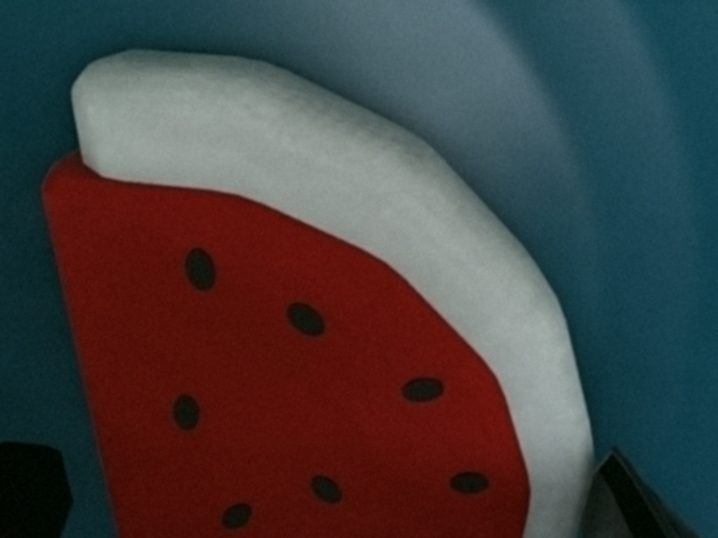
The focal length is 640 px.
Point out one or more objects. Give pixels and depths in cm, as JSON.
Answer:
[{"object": "red watermelon slice", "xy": [306, 236], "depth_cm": 8.0}]

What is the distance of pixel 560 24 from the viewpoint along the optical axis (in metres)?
0.096

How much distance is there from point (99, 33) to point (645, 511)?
106 millimetres

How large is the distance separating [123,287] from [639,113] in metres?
0.081

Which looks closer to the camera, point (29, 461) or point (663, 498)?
point (29, 461)

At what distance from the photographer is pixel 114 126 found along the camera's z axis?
2.99 inches

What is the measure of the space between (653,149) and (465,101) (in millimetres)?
31

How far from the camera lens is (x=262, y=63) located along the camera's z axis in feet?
0.299

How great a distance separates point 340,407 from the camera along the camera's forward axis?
0.090 m

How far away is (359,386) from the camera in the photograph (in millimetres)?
89

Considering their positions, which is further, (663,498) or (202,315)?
(663,498)

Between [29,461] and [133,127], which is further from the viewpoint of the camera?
[29,461]

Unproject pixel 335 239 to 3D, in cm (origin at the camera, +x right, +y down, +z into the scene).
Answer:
(-0.3, -0.4, 8.1)

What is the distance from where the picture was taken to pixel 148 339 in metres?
0.086

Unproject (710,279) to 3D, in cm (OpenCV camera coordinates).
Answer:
(6.1, 0.2, 11.0)

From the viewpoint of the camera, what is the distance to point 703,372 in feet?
0.386

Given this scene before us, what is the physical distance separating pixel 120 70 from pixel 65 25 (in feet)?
0.093

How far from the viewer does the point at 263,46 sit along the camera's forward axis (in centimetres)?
9.9
